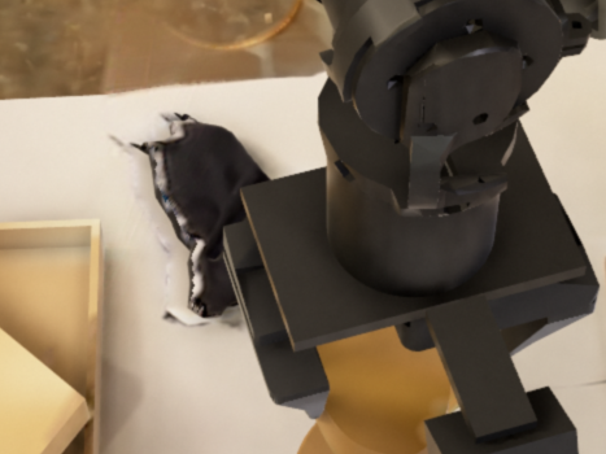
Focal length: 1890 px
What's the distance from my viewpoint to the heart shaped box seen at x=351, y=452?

about 0.697 metres

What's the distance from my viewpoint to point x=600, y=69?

about 0.995 metres

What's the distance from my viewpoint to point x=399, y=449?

about 0.686 metres

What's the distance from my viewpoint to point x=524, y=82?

about 0.538 metres

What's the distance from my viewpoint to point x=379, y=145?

about 0.578 metres

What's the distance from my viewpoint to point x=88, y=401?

about 0.866 metres

